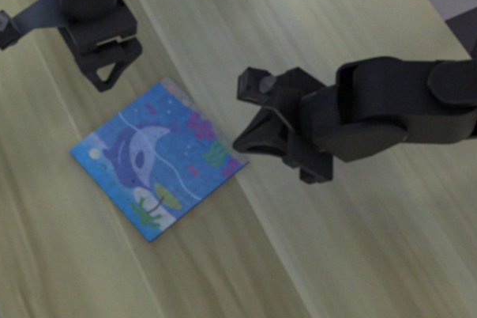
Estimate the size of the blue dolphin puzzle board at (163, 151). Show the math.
True size ≈ 14.6 cm
Edges: (109, 197), (207, 116)
Size in the image = √((207 - 109)² + (197 - 116)²) = 127 px
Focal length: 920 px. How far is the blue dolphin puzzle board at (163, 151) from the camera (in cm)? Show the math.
Depth = focal length × true size / size in the image = 920 × 14.6 / 127 = 105.8 cm
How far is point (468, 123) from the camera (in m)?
0.82
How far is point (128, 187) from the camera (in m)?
1.02
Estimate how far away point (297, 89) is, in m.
0.89
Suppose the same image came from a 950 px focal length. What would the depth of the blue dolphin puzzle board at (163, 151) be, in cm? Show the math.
Depth = focal length × true size / size in the image = 950 × 14.6 / 127 = 109.2 cm
